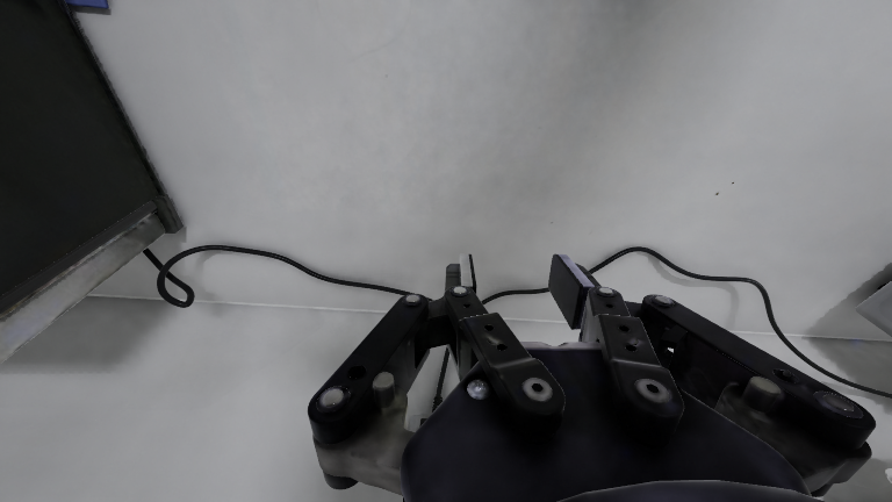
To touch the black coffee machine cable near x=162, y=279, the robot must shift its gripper 36.2 cm left, 9.3 cm down and 15.5 cm forward.
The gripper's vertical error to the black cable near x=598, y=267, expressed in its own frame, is 12.1 cm down.
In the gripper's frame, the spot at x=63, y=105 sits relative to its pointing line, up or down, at 8.6 cm up.
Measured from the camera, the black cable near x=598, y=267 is 44.4 cm away.
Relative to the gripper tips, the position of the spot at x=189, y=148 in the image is higher.
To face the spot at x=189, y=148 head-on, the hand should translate 31.7 cm left and 4.6 cm up.
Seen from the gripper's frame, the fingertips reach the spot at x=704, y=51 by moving 21.0 cm right, 13.5 cm up and 19.9 cm forward.
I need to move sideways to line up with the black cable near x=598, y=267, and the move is 18.1 cm right.
